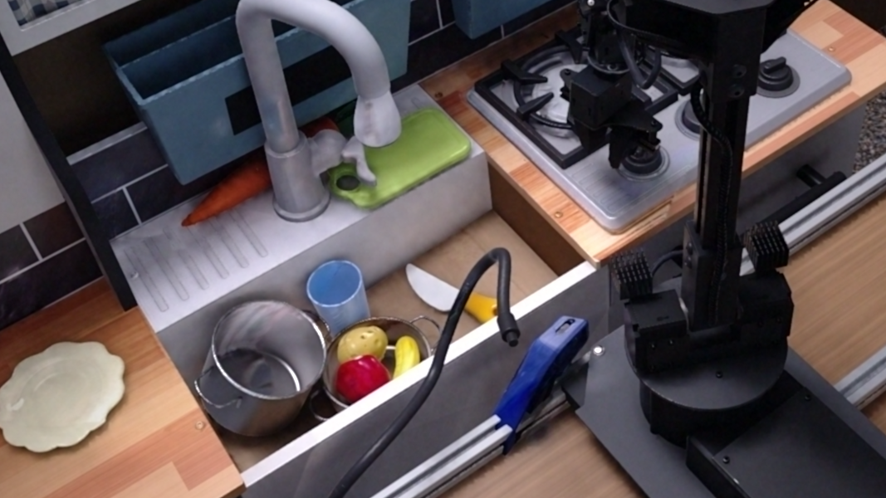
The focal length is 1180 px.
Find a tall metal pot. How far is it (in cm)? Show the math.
Pixel: (244, 394)
Edge pixels: (237, 433), (286, 303)
Size in the image = sqrt((286 - 237)^2 + (433 - 303)^2) = 139 px
True size: about 11.0 cm
Depth = focal length * true size / size in the image = 1180 * 11.0 / 139 = 93.4 cm
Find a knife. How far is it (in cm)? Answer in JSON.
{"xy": [426, 285], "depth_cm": 106.2}
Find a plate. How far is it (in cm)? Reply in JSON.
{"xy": [55, 388], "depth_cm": 90.8}
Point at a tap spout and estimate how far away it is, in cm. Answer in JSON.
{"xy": [295, 2], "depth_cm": 83.6}
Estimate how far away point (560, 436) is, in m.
0.86
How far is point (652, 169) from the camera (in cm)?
101.1
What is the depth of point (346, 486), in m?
0.76
